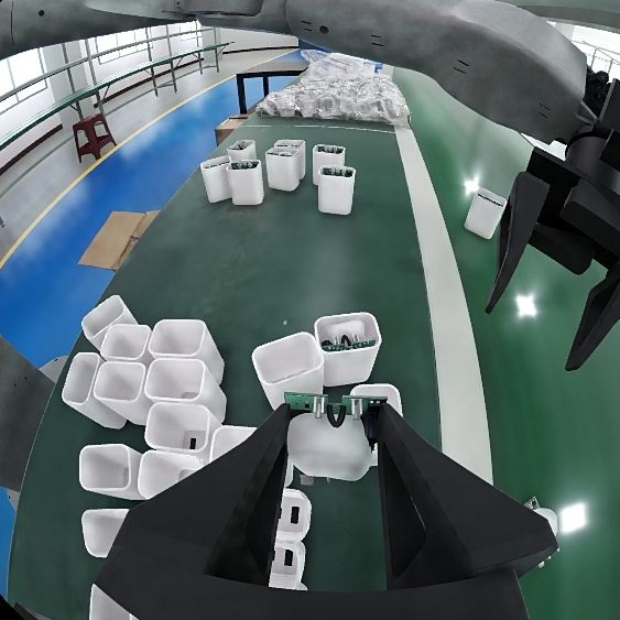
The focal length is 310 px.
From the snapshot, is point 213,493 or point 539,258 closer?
point 213,493

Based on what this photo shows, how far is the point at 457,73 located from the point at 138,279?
37.8 cm

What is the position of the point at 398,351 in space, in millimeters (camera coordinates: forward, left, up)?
(252, -74, -36)

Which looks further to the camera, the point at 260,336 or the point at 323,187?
the point at 323,187

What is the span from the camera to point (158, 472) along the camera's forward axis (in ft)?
0.532

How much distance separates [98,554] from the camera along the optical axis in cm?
10.9

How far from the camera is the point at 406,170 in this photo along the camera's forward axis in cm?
45.4

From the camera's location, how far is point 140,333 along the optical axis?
21.4 cm

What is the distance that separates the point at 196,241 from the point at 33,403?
338 mm

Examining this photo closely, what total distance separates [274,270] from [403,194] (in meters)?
0.229

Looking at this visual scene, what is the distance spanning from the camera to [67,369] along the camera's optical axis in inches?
9.54

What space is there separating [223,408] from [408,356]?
155 mm

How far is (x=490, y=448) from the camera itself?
0.198 meters

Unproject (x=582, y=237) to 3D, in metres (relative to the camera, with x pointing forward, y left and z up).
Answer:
(0.147, -0.184, 0.048)

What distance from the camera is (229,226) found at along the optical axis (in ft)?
1.195

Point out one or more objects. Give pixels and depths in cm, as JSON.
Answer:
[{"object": "filled charger housing", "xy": [286, 178], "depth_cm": 39.4}, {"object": "circuit board", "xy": [323, 444], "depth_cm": 9.6}, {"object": "white charger housing", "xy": [355, 365], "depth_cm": 20.9}, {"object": "empty housing", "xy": [129, 385], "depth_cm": 21.5}]

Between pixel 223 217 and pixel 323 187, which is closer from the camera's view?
pixel 323 187

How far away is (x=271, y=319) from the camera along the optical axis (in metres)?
0.276
